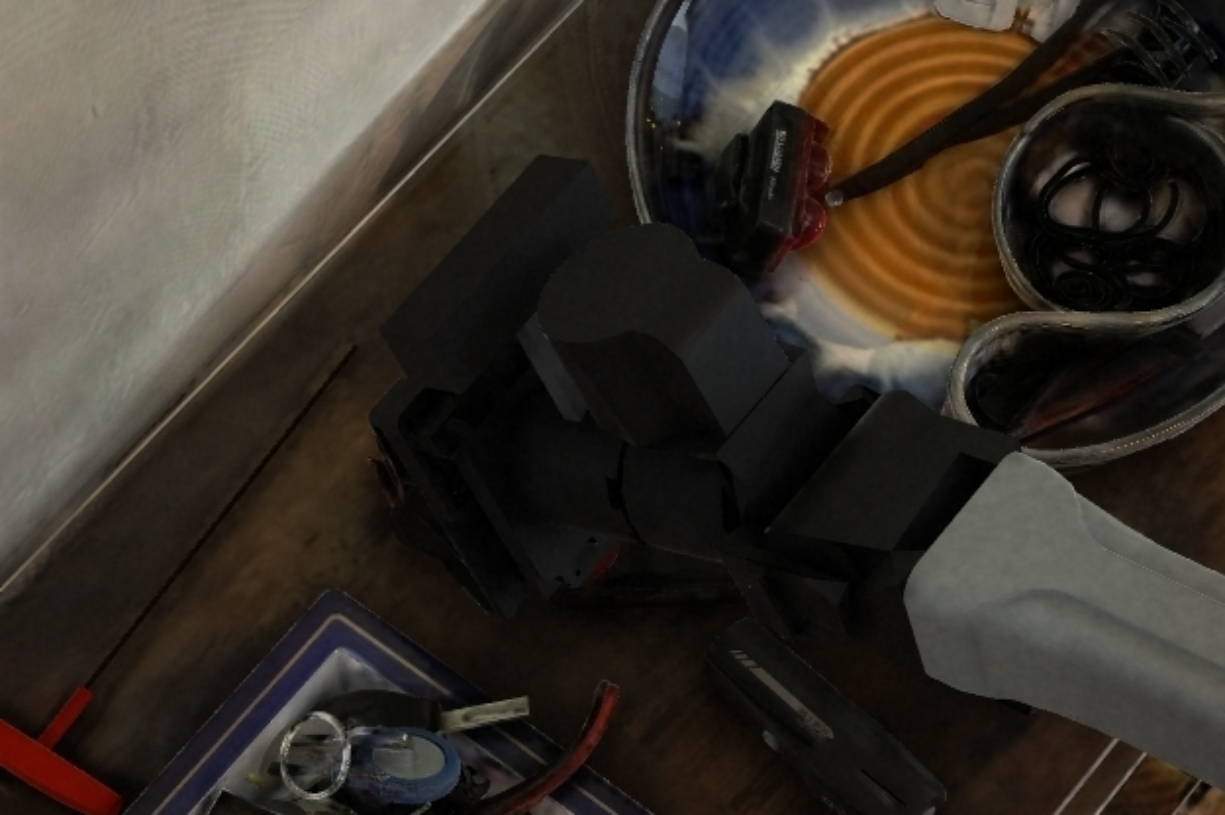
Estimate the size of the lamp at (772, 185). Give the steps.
True size ≈ 6.8 cm
Edges: (760, 272), (785, 101)
Size in the image = sqrt((785 - 760)^2 + (272 - 101)^2) = 173 px
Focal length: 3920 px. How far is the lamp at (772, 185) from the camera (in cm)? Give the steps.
Depth = focal length * true size / size in the image = 3920 * 6.8 / 173 = 154.1 cm
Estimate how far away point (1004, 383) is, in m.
1.511
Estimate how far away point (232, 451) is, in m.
1.499
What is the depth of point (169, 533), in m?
1.482
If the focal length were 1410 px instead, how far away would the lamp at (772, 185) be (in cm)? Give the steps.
Depth = focal length * true size / size in the image = 1410 * 6.8 / 173 = 55.4 cm
